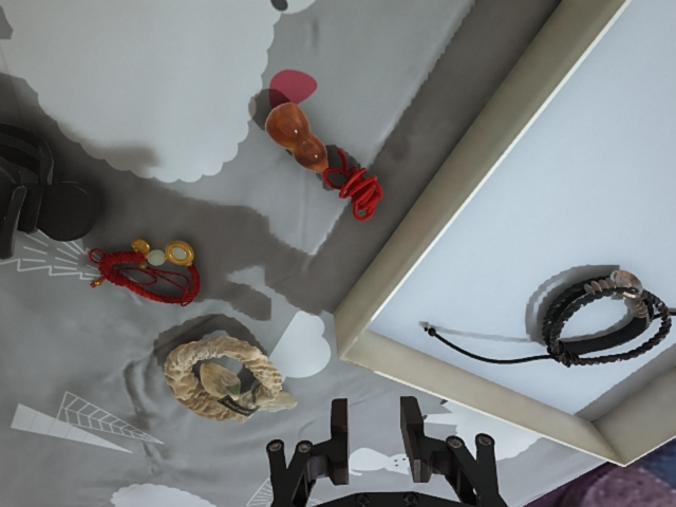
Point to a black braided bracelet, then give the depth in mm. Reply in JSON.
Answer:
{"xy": [635, 292], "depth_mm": 184}

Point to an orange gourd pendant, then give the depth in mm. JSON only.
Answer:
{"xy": [356, 185], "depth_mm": 152}

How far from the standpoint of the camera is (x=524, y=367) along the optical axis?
234 mm

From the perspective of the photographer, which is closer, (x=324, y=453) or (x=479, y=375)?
(x=324, y=453)

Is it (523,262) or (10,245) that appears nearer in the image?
(10,245)

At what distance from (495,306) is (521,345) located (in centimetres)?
4.2

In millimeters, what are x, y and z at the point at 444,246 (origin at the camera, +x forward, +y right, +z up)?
(183, 58, 4)

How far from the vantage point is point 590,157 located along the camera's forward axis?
0.530ft

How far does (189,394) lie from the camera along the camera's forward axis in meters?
0.21

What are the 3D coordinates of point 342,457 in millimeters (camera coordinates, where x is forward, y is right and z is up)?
(136, 2, -82)

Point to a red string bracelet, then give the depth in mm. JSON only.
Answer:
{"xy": [179, 257], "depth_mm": 177}

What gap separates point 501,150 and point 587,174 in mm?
72

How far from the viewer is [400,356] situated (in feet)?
0.67

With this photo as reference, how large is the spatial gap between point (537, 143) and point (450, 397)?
0.473 ft

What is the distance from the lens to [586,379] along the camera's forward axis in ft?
0.80

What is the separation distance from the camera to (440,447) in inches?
5.45

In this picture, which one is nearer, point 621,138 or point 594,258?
point 621,138

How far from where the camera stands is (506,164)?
0.16m

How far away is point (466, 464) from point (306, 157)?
5.41 inches

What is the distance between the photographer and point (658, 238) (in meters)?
0.19
